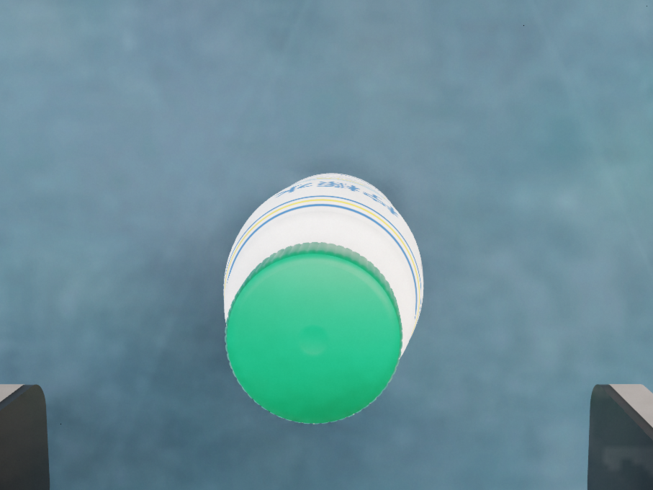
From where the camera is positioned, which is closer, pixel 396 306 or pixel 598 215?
pixel 396 306

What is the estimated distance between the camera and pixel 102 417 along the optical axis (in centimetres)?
40.0

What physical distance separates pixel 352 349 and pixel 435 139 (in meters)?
0.202

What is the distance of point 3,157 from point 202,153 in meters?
0.089

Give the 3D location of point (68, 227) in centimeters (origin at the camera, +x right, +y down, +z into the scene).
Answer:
(-11.6, -0.8, 39.1)

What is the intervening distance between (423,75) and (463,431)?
16.4 centimetres

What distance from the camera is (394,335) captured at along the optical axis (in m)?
0.197

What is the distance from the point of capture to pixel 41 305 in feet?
1.296

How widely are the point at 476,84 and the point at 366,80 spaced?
0.160 feet

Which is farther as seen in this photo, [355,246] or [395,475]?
[395,475]

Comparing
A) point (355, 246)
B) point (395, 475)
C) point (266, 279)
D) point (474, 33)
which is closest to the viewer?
point (266, 279)

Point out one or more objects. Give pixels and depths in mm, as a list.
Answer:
- green cap (300, 336): 197 mm

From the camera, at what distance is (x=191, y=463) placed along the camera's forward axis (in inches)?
15.82

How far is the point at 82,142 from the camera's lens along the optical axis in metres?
0.386

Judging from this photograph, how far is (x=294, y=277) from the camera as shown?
0.196 m

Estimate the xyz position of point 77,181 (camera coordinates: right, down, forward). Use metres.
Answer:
(-0.111, -0.028, 0.388)

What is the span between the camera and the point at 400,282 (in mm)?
229

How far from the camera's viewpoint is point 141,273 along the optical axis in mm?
392
